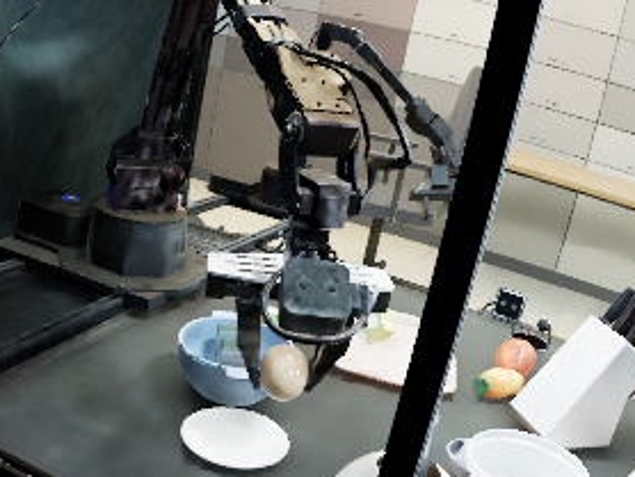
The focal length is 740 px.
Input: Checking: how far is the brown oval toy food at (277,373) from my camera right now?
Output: I'd say 60.6cm.
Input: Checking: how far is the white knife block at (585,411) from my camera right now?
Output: I'd say 74.5cm.
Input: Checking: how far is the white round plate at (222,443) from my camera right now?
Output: I'd say 64.8cm.
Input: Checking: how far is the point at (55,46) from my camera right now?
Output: I'd say 100.8cm.
